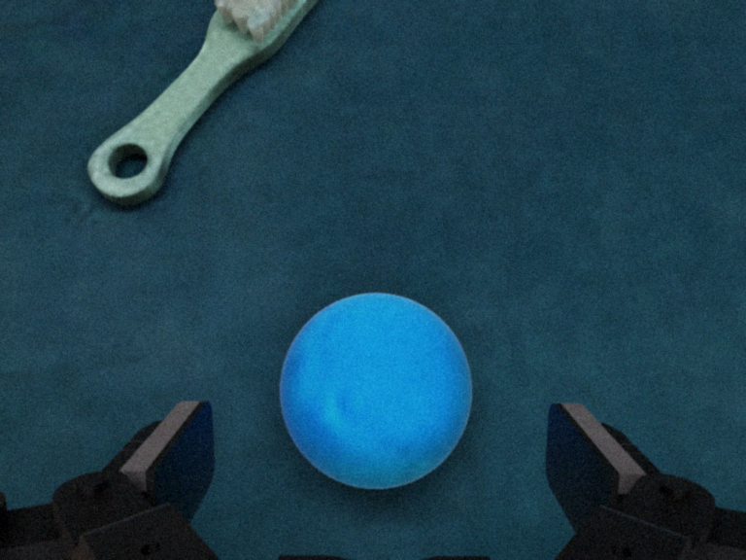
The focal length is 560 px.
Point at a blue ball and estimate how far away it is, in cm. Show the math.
Location: (356, 381)
Edges: (375, 292), (375, 489)
Apparent size = 489 - 292 = 197 px
True size ≈ 5.9 cm
Depth = focal length * true size / apparent size = 560 * 5.9 / 197 = 16.8 cm
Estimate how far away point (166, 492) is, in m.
0.111
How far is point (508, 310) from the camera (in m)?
0.230
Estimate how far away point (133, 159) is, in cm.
25.2
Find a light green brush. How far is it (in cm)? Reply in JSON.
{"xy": [158, 126], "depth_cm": 24.7}
